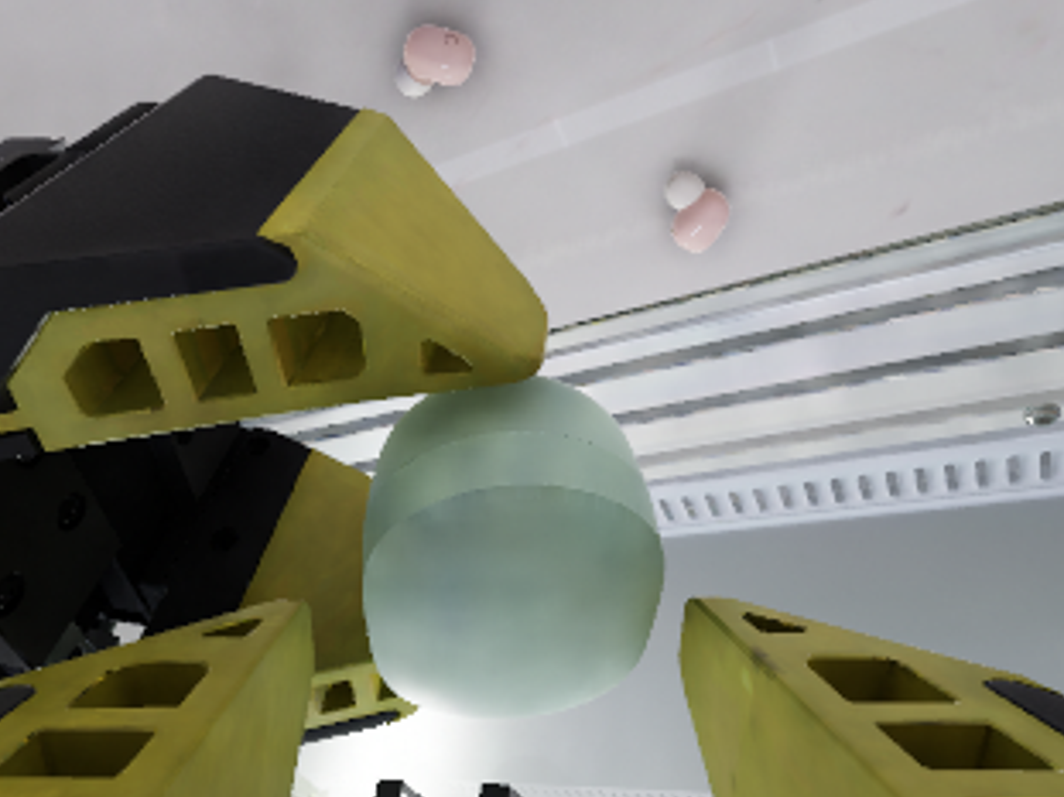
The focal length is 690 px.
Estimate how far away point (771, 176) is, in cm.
22.4
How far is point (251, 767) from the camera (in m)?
0.07
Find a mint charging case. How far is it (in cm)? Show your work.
Pixel: (463, 562)
Opposite edges: (362, 545), (662, 545)
Span in pixels = 662 − 362 = 300 px
True span ≈ 3.7 cm
Depth = focal length × true span ÷ span in pixels = 690 × 3.7 ÷ 300 = 8.5 cm
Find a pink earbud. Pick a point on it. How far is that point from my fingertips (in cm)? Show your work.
Where the fingertips would meet: at (496, 615), depth ≈ 10.0 cm
Pink earbud: at (419, 73), depth ≈ 20.9 cm
Ahead = object depth − fingertip depth = 20.9 − 10.0 = 10.9 cm
Right of the fingertips ≈ -1.9 cm
Down from the fingertips ≈ -11.5 cm
Distance = √(ahead² + right² + down²) = √(10.9² + (-1.9)² + (-11.5)²) = 16.0 cm
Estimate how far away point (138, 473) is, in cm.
13.8
